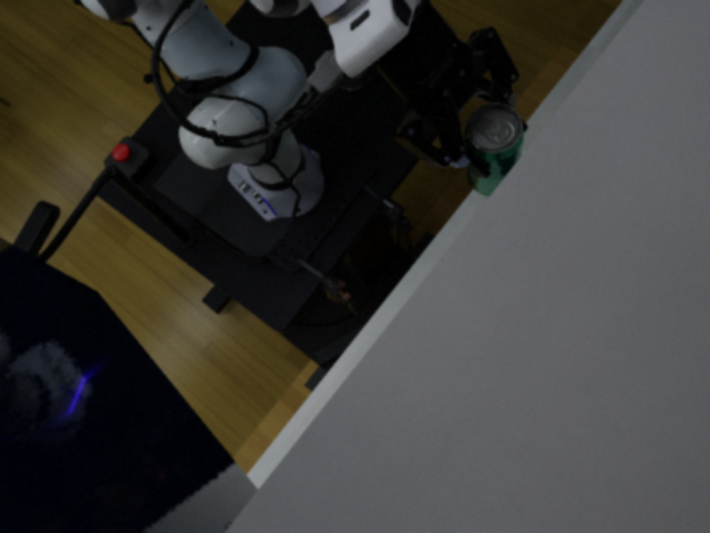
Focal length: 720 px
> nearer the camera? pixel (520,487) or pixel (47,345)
pixel (520,487)
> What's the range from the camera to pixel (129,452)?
about 56.8 centimeters
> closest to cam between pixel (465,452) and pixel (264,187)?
pixel (465,452)
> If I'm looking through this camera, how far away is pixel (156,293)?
about 251.2 centimeters
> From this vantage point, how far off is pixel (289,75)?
about 121.8 centimeters
